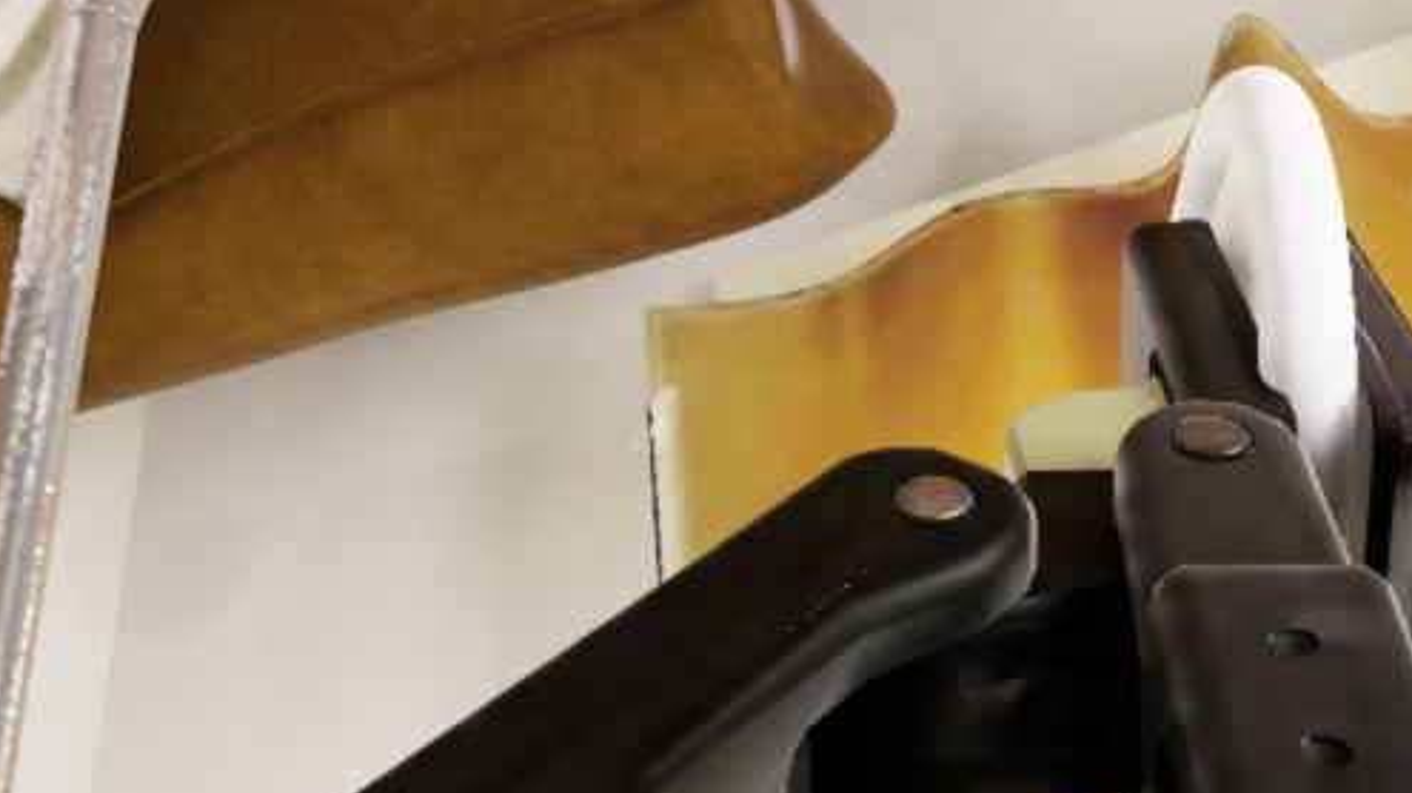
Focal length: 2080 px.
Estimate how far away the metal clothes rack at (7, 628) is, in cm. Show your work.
Physical span ≈ 2.3 cm
Edge pixels: (17, 258), (96, 272)
Span in the image = sqrt((96 - 17)^2 + (272 - 258)^2) = 80 px
Depth = focal length * physical span / span in the image = 2080 * 2.3 / 80 = 59.8 cm
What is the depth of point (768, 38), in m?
1.427
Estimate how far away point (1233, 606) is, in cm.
10.4
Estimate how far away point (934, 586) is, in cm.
11.7
